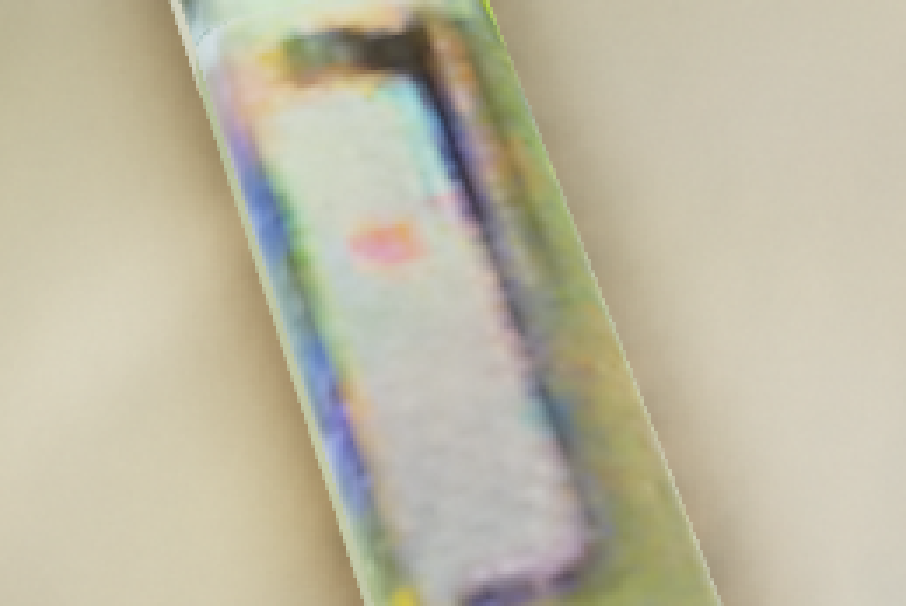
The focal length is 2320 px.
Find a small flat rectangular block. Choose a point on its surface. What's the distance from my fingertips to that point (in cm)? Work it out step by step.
Where the fingertips would meet: at (401, 101), depth ≈ 10.4 cm
Small flat rectangular block: at (505, 380), depth ≈ 18.2 cm
Ahead = object depth − fingertip depth = 18.2 − 10.4 = 7.8 cm
Right of the fingertips ≈ 1.0 cm
Down from the fingertips ≈ 0.3 cm
Straight-line distance = √(ahead² + right² + down²) = √(7.8² + 1.0² + 0.3²) = 7.9 cm
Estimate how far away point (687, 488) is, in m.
0.191
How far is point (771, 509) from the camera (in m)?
0.191
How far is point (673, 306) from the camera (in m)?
0.198
